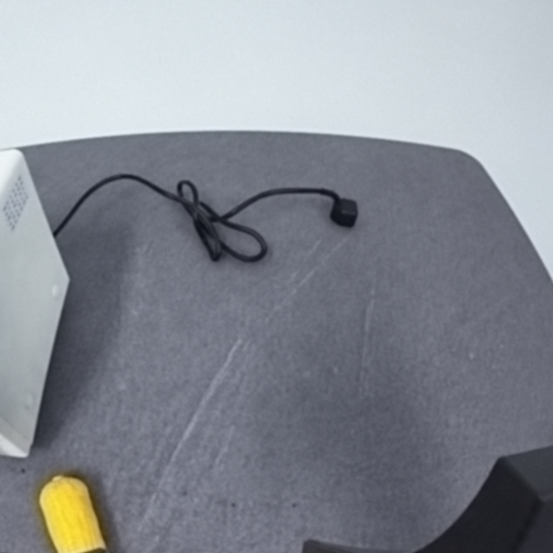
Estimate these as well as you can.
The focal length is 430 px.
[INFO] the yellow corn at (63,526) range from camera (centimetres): 26
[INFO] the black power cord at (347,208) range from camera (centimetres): 56
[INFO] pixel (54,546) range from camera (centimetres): 28
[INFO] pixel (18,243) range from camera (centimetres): 30
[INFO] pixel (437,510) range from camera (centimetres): 35
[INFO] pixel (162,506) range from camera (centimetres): 32
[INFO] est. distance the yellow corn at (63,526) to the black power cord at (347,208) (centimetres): 48
